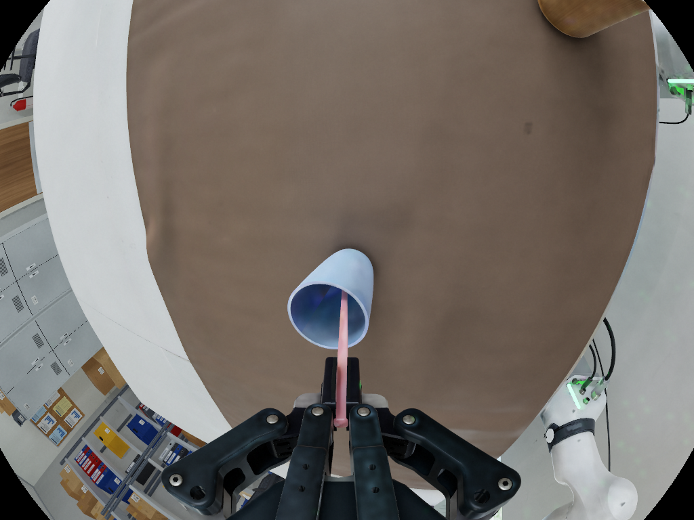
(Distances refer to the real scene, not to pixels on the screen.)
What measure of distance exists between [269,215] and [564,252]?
37.7cm

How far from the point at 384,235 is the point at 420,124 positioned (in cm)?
13.0

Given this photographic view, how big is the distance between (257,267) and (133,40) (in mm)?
471

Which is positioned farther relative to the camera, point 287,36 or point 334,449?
point 334,449

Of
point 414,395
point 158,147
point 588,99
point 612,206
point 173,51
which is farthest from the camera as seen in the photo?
point 414,395

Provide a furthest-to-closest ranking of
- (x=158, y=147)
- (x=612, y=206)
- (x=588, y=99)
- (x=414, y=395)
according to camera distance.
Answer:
(x=414, y=395) > (x=158, y=147) > (x=612, y=206) > (x=588, y=99)

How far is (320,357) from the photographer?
432mm

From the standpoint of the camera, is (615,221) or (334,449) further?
(334,449)

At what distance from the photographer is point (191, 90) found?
0.28m

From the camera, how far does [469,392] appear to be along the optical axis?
391mm

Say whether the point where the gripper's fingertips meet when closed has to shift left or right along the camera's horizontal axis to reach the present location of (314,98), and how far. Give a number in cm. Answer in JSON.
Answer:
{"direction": "left", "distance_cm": 3.2}

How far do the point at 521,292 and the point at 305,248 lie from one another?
28.4cm

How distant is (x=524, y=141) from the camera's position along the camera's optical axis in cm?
22.3

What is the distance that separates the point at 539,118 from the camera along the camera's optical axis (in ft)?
0.68

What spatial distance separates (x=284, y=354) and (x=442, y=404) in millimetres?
296

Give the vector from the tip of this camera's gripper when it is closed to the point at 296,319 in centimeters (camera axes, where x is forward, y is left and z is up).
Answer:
(11.8, 4.8, 0.4)

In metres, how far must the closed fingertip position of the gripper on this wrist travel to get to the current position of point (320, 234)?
0.21

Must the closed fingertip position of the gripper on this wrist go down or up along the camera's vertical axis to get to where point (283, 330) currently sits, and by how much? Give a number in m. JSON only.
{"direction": "down", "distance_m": 0.052}

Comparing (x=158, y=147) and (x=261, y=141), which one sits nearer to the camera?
(x=261, y=141)

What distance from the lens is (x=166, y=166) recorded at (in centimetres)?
34.4

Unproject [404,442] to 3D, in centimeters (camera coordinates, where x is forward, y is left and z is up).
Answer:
(9.0, -2.3, -7.3)

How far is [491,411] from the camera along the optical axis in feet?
1.32

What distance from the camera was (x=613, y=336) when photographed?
38.9 cm

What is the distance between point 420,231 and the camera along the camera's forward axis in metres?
0.30

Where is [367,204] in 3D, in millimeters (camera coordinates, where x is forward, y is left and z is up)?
(300, -23, 63)

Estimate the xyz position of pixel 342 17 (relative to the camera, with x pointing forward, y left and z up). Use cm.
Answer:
(20.9, 0.5, 25.9)

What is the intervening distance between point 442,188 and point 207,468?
0.29 metres
